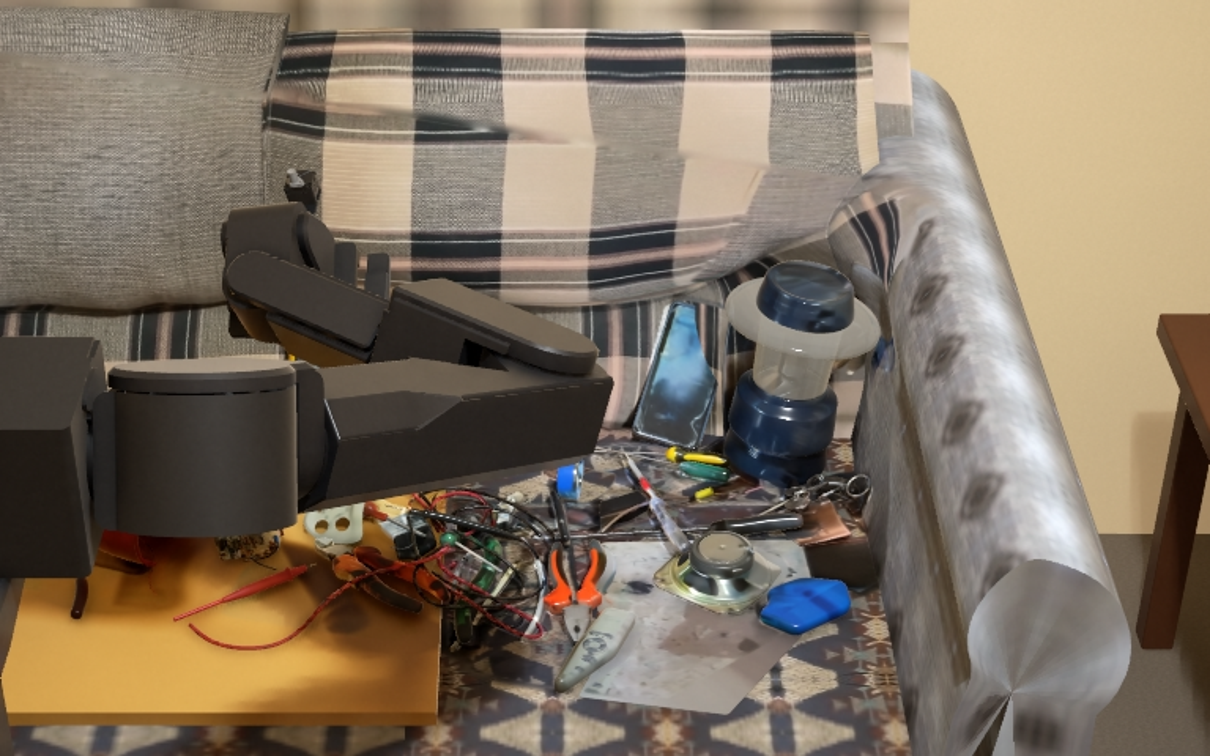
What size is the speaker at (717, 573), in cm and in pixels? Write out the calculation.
Physical span ≈ 8.5 cm
Edges: (694, 603), (746, 538)
Apparent span = √((746 − 694)² + (603 − 538)²) = 83 px
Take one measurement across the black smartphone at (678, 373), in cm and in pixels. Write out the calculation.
Physical span ≈ 7.4 cm
Edges: (650, 365), (716, 385)
Apparent span = √((716 − 650)² + (385 − 365)²) = 69 px
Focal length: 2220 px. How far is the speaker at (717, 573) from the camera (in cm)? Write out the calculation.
Distance = focal length × physical span ÷ apparent span = 2220 × 8.5 ÷ 83 = 227.3 cm
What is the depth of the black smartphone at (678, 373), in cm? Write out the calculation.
Distance = focal length × physical span ÷ apparent span = 2220 × 7.4 ÷ 69 = 238.1 cm
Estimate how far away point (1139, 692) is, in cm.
269.4
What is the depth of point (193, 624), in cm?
209.3
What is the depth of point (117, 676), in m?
2.030
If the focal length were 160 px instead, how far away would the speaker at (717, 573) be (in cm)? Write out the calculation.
Distance = focal length × physical span ÷ apparent span = 160 × 8.5 ÷ 83 = 16.4 cm
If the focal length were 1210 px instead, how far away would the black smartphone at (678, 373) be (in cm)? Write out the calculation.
Distance = focal length × physical span ÷ apparent span = 1210 × 7.4 ÷ 69 = 129.8 cm
